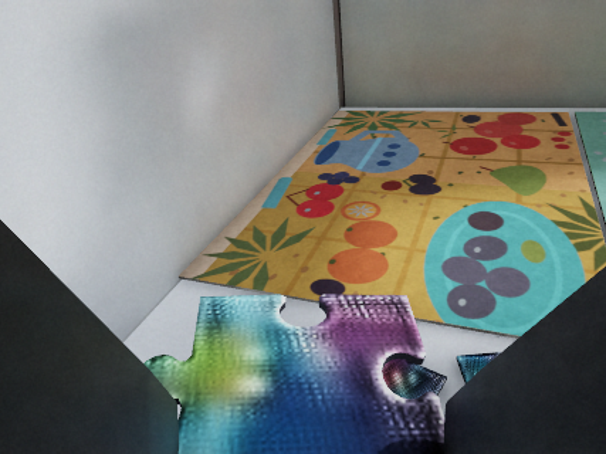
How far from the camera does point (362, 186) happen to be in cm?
34.7

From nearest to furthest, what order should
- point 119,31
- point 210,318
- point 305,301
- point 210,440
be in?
point 210,440
point 210,318
point 119,31
point 305,301

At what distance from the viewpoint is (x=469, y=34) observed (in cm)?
44.8

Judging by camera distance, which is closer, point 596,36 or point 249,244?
point 249,244

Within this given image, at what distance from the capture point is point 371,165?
0.378 meters

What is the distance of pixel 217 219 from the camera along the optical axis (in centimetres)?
30.8

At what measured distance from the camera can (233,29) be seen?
0.303 meters

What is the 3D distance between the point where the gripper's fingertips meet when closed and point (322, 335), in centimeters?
2.3

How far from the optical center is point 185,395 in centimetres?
8.3

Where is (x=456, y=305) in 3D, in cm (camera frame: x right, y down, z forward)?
(7.5, 3.9, 22.6)

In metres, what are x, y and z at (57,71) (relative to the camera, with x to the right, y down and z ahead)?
(-0.100, -0.063, 0.184)

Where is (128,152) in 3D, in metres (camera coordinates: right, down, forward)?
(-0.087, -0.037, 0.225)

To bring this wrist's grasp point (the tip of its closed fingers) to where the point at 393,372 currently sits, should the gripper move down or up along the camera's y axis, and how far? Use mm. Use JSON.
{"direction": "down", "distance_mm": 28}

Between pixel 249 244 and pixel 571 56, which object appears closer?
pixel 249 244

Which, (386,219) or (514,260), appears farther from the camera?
(386,219)

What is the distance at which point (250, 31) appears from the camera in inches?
12.74

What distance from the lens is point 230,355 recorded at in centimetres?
9.1

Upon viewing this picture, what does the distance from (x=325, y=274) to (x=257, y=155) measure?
0.440 feet

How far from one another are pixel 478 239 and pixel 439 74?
266 mm

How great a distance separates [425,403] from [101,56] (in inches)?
7.79

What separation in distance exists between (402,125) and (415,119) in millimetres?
19

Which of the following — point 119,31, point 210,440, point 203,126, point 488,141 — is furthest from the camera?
point 488,141

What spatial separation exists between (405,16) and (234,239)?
1.014 ft

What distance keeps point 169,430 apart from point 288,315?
0.168 metres

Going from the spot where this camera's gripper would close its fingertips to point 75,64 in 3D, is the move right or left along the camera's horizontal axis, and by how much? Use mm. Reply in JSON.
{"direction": "left", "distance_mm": 97}

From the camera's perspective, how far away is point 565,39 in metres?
0.422

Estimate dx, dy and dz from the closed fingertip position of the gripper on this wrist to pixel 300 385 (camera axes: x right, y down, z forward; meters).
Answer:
(-0.001, -0.004, 0.010)
